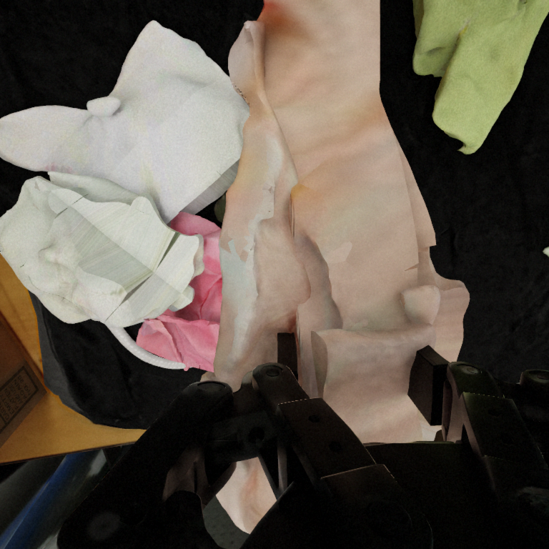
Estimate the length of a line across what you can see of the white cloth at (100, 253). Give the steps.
Actual size ≈ 12.4 cm
Edges: (92, 320), (110, 180)
Apparent size = √((110 − 92)² + (320 − 180)²) = 141 px
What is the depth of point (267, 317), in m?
0.153
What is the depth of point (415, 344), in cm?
13.9
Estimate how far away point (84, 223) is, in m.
0.317
